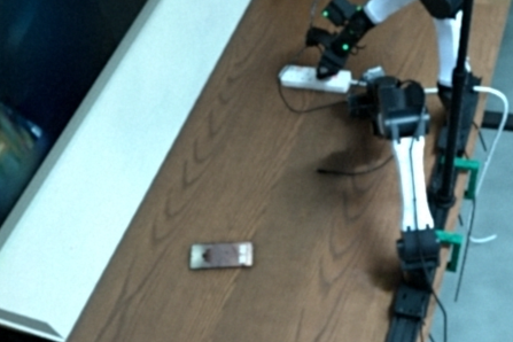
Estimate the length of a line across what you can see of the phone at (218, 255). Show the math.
Real size ~ 16.1 cm
Edge pixels: (190, 257), (253, 254)
Size in pixels = sqrt((253 - 190)**2 + (257 - 254)**2) = 63 px
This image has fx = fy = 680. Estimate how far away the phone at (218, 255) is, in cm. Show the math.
Depth = focal length * real size / size in pixels = 680 * 16.1 / 63 = 173.8 cm
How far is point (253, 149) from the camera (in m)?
1.929
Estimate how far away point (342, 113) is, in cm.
194.9
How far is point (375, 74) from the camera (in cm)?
180.6
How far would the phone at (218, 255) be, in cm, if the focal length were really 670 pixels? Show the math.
Depth = focal length * real size / size in pixels = 670 * 16.1 / 63 = 171.2 cm
